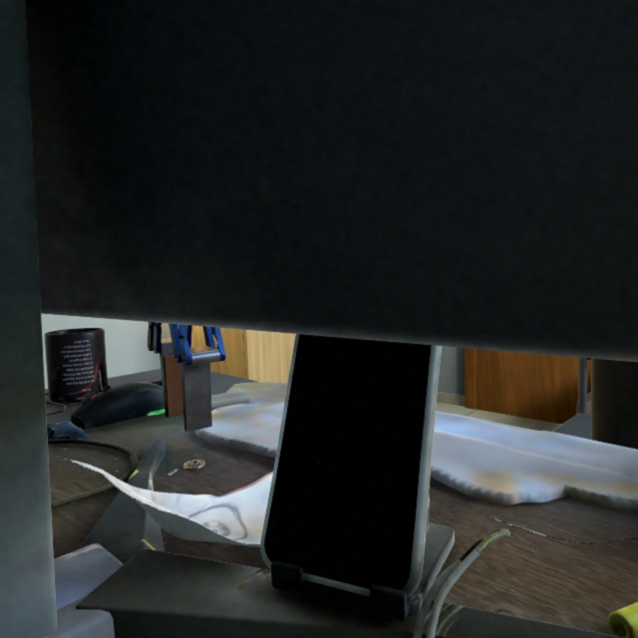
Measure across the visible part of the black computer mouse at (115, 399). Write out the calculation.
Physical size ~ 4.3 cm
Edge pixels: (112, 386), (120, 421)
Size in pixels = sqrt((120 - 112)**2 + (421 - 386)**2) = 36 px
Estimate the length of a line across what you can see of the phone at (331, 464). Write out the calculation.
Physical size ~ 7.6 cm
Edge pixels: (275, 459), (430, 473)
Size in pixels = sqrt((430 - 275)**2 + (473 - 459)**2) = 156 px
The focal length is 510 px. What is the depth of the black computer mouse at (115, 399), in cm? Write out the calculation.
Depth = focal length * physical size / size in pixels = 510 * 4.3 / 36 = 60.9 cm
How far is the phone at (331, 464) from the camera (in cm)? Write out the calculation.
Depth = focal length * physical size / size in pixels = 510 * 7.6 / 156 = 24.8 cm
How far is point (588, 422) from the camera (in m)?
1.434
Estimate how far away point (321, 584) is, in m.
0.227
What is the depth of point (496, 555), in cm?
29.1
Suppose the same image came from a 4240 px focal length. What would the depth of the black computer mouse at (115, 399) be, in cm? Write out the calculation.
Depth = focal length * physical size / size in pixels = 4240 * 4.3 / 36 = 506.4 cm
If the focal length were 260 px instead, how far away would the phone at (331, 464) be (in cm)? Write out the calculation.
Depth = focal length * physical size / size in pixels = 260 * 7.6 / 156 = 12.7 cm
